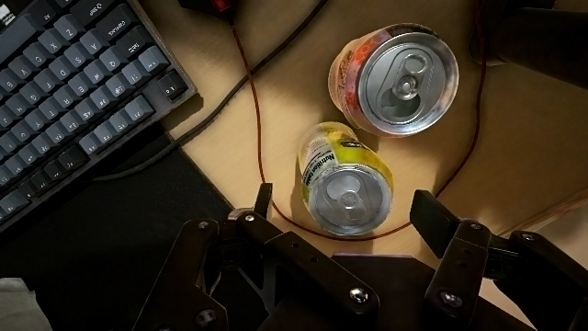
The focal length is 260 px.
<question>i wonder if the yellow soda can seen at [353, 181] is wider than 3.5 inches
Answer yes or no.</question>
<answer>No.</answer>
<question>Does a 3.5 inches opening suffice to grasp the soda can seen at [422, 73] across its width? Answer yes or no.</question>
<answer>Yes.</answer>
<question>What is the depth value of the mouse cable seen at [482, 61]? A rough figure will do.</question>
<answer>9 inches.</answer>
